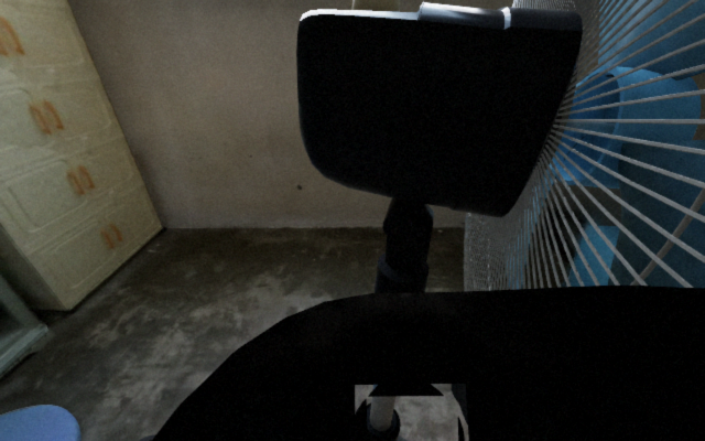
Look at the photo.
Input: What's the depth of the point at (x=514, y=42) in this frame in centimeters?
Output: 13.6
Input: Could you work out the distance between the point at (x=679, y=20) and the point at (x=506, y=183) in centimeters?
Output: 11.8
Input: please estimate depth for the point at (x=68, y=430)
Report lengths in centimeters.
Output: 79.3
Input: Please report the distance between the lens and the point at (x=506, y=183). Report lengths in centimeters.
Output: 16.8
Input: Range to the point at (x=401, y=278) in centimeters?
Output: 22.7
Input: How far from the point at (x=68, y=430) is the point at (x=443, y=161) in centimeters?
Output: 119.3
